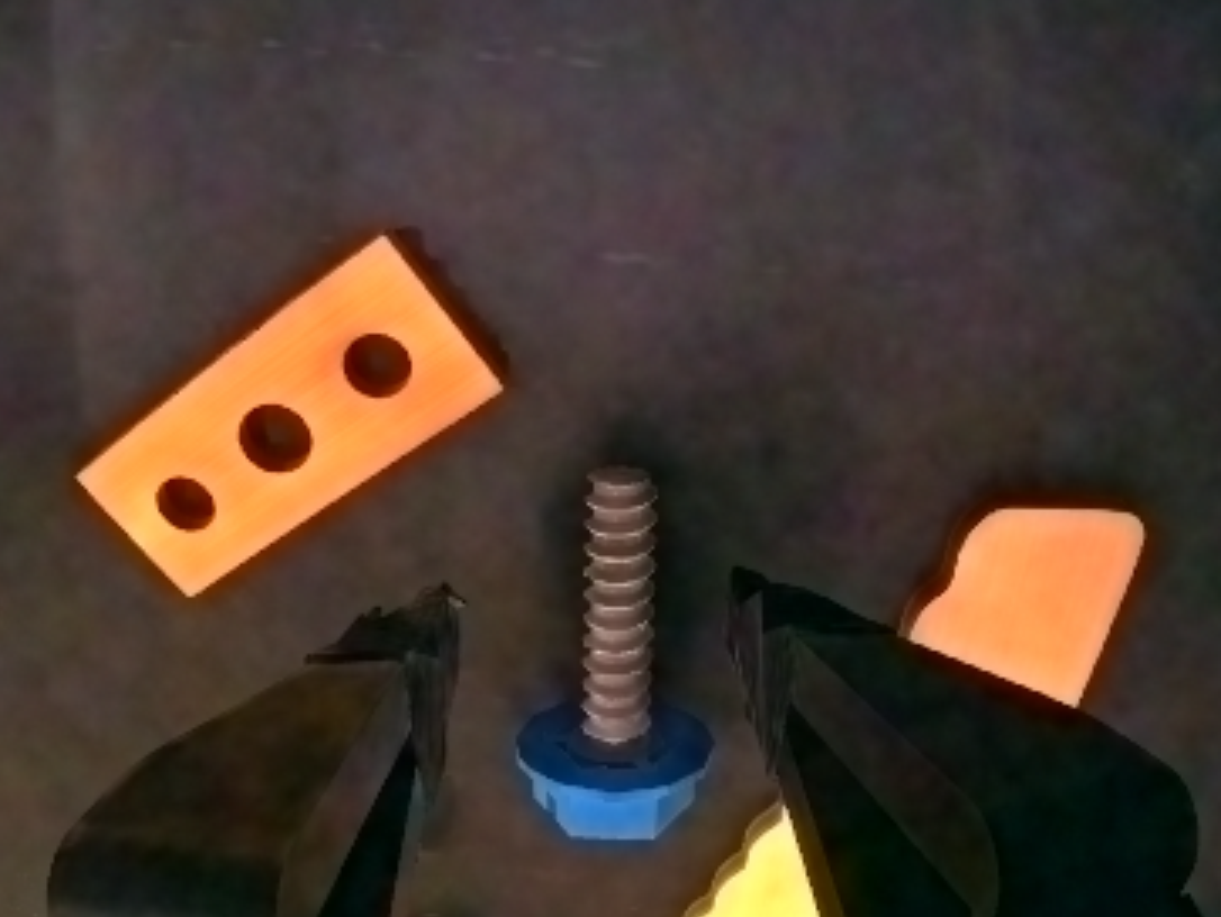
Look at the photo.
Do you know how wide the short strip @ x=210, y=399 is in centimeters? 3.0cm.
